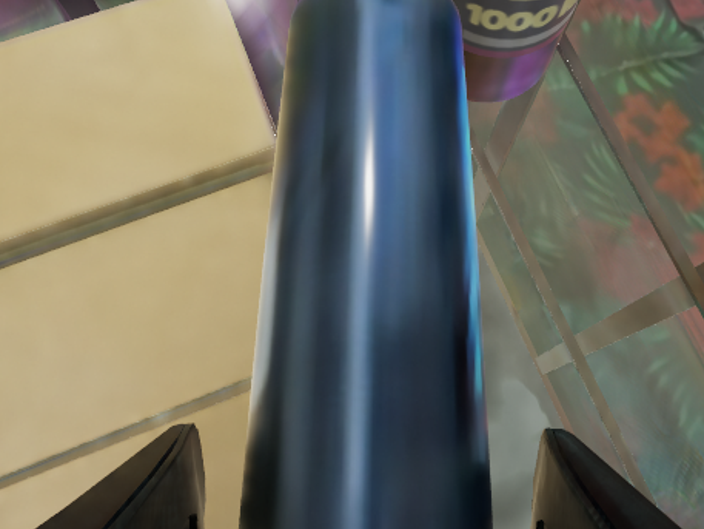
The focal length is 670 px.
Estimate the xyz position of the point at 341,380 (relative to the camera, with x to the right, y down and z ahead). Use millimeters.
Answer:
(-1, 14, 80)

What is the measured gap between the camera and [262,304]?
0.09 metres

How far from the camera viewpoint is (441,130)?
3.64 inches

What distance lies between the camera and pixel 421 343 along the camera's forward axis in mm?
82

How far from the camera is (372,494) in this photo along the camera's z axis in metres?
0.08

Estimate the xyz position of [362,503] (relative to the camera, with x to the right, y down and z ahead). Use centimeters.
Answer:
(0.1, 2.7, 7.6)

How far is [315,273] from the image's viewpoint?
0.09 m

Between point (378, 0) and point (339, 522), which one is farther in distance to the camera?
point (378, 0)

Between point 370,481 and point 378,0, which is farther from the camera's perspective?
point 378,0

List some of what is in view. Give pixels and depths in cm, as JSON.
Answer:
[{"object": "dark blue handheld mixer", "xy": [376, 303], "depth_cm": 8.3}]

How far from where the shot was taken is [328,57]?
0.10 meters

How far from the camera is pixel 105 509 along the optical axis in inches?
2.78

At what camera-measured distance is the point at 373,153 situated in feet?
0.29

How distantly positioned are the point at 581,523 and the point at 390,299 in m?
0.03

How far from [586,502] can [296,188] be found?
0.05 meters

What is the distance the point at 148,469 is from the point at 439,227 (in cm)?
4.6

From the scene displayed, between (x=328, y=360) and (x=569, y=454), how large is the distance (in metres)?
0.03
